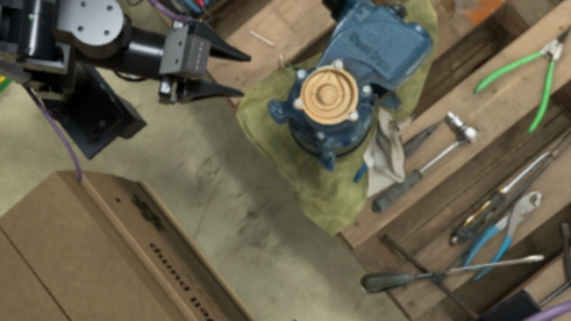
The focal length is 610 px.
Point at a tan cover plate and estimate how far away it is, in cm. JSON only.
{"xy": [327, 87], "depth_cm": 78.6}
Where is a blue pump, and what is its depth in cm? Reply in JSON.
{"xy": [370, 45], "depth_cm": 77.9}
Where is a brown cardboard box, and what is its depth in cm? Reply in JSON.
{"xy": [98, 305], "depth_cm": 88.7}
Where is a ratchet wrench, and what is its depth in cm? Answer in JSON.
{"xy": [415, 175], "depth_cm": 93.1}
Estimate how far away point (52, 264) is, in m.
0.90
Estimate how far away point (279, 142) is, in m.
0.98
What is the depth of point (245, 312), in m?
1.23
